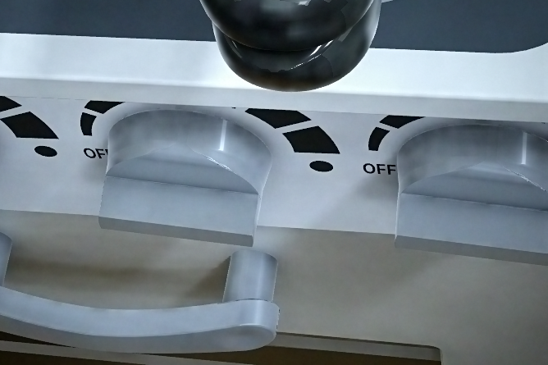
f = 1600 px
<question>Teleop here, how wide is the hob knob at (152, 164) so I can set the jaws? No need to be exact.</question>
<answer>Approximately 4 cm.</answer>
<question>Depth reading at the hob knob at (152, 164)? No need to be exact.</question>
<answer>Approximately 38 cm.</answer>
